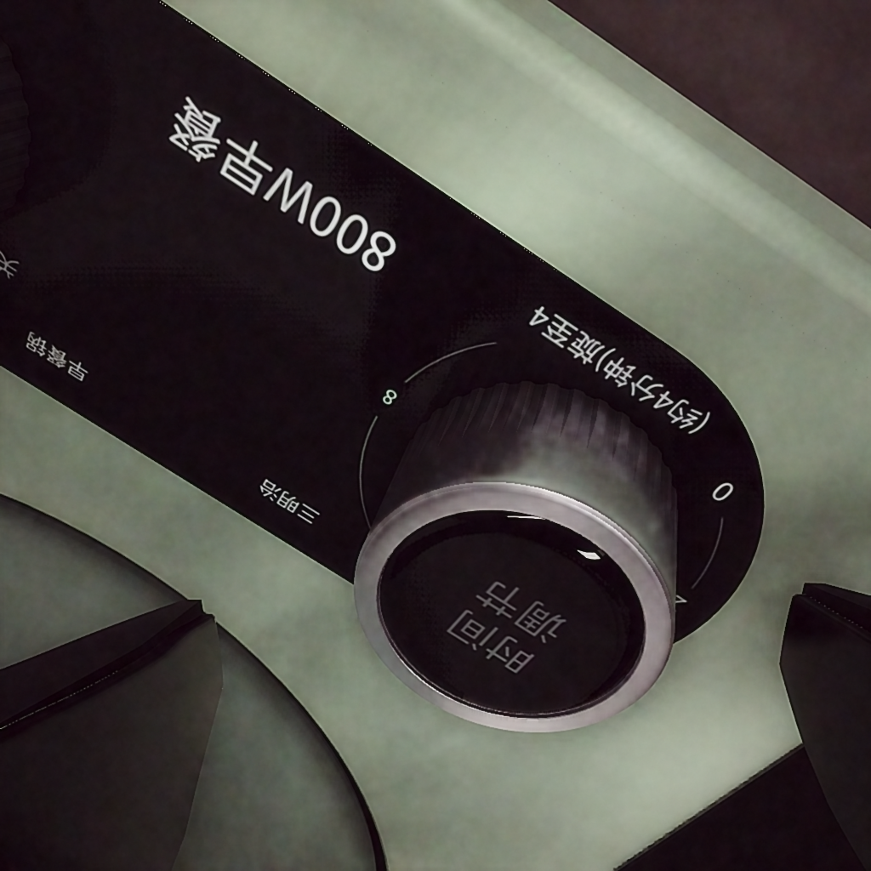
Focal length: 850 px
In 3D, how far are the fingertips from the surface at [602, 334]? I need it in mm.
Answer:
30
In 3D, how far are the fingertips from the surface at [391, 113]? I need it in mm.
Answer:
50
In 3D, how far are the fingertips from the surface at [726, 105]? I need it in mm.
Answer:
88
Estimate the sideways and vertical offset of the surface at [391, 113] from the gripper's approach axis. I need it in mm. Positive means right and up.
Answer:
-11, 46
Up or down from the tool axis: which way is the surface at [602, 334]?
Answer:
up
